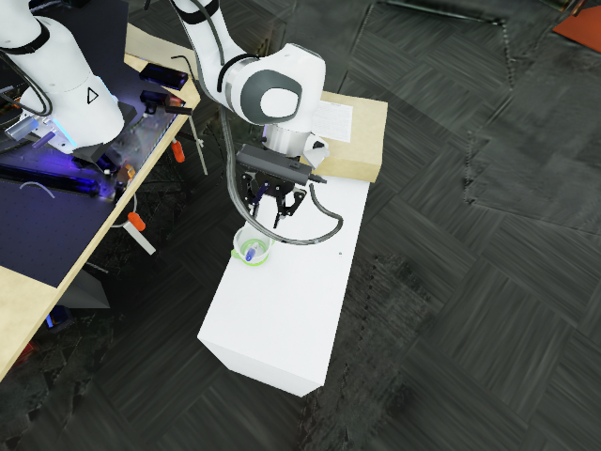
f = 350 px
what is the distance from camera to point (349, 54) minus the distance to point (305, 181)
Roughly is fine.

Approx. 6 ft.

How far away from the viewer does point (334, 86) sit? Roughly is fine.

Approx. 7 ft.

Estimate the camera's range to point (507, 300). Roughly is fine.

Approx. 5 ft.

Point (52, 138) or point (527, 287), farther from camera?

Point (527, 287).

